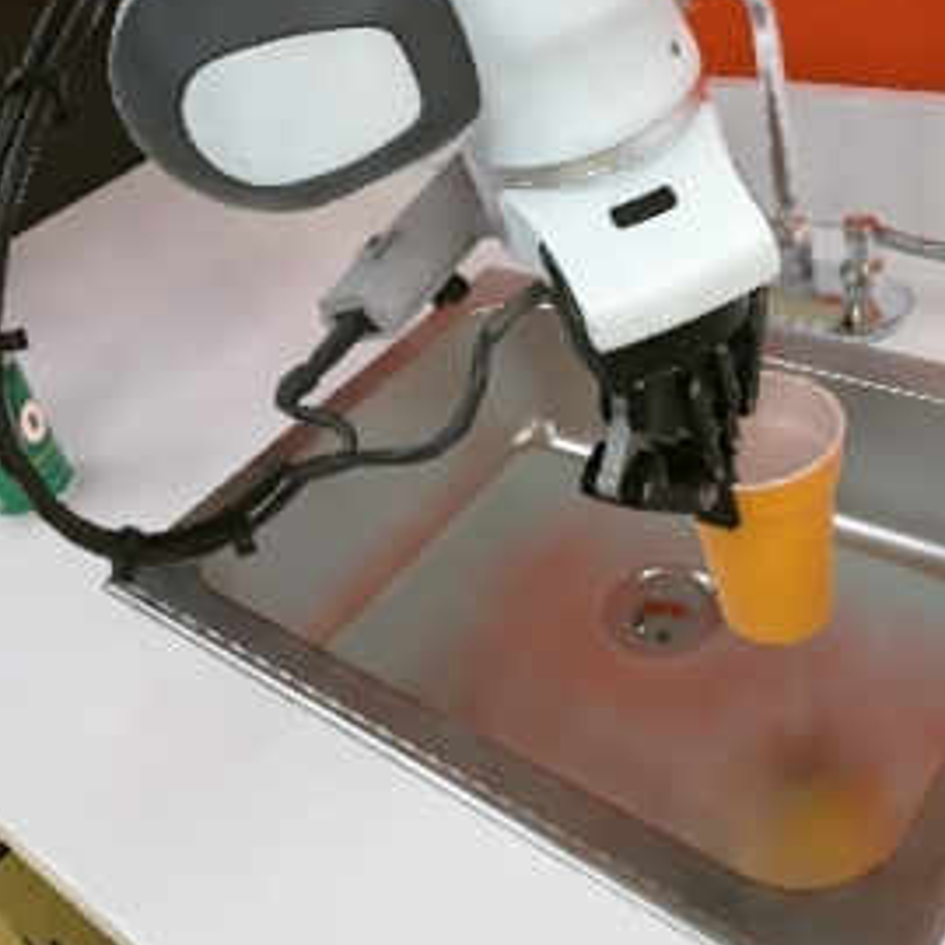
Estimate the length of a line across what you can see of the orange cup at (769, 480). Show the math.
Actual span ≈ 13.2 cm
Edge pixels: (757, 640), (777, 374)
Span in the image = √((777 − 757)² + (640 − 374)²) = 267 px
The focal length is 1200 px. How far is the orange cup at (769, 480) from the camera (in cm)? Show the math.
Distance = focal length × actual span / span in the image = 1200 × 13.2 / 267 = 59.3 cm
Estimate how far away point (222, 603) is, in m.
0.653
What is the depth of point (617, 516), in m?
0.802
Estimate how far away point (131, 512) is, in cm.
74.6
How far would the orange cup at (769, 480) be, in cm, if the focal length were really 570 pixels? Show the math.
Distance = focal length × actual span / span in the image = 570 × 13.2 / 267 = 28.2 cm
